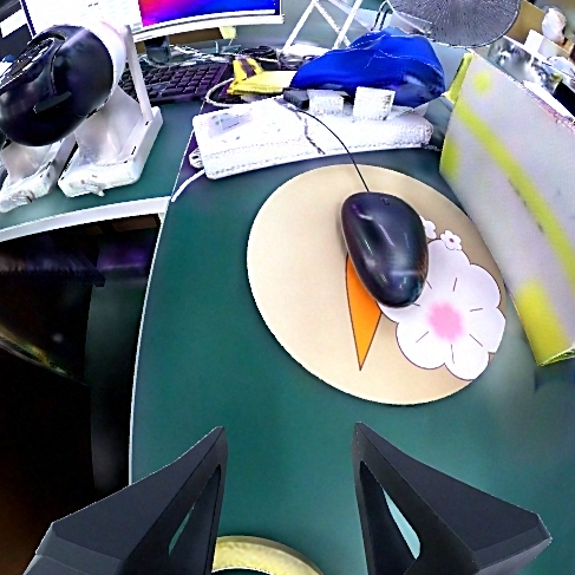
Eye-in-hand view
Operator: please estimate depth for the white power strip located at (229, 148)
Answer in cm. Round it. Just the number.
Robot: 25
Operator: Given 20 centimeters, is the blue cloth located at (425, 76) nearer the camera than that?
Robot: Nope
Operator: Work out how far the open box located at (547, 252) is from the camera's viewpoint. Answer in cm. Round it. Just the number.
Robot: 17
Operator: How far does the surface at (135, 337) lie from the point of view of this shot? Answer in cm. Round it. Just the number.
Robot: 94
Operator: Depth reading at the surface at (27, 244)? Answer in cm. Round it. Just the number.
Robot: 69
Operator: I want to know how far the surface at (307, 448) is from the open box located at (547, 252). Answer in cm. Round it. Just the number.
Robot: 22
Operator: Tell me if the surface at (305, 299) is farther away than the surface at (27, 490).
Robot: Nope
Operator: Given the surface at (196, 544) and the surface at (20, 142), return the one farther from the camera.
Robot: surface at (20, 142)
